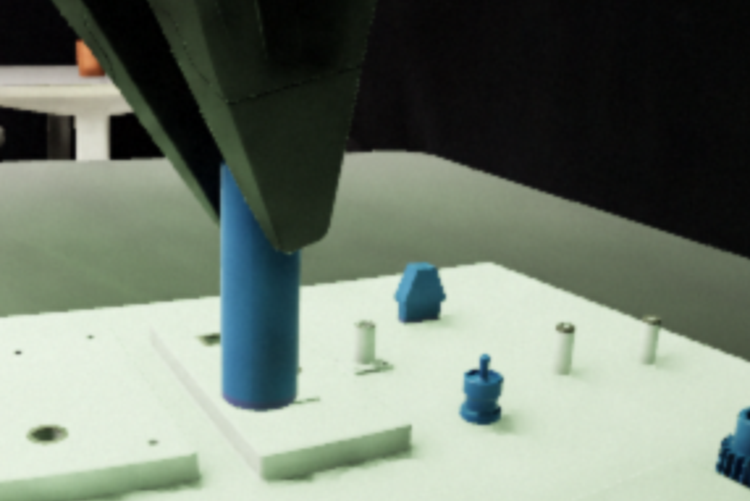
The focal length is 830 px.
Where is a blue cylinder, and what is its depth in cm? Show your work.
Position in the image: (250, 308)
Endpoints: (220, 285), (300, 285)
Size in pixels = 300 - 220 = 80 px
Physical size ≈ 1.6 cm
Depth = focal length * physical size / size in pixels = 830 * 1.6 / 80 = 16.6 cm
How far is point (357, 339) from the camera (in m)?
0.305
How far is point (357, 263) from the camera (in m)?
0.480
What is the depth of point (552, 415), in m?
0.264
